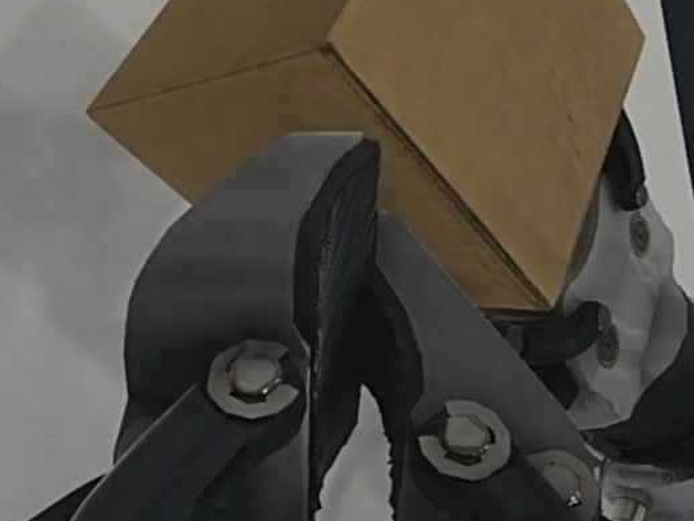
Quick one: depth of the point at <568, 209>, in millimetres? Looks like 179 millimetres.
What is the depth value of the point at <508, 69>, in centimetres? Estimated at 16.5 centimetres.
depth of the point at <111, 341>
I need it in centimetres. 29.9 centimetres from the camera.
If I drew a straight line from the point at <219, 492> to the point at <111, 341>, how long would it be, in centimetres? They're about 23.7 centimetres apart.
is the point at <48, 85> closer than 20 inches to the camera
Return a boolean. True
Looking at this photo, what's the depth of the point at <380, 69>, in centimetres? Looks like 13.9 centimetres.
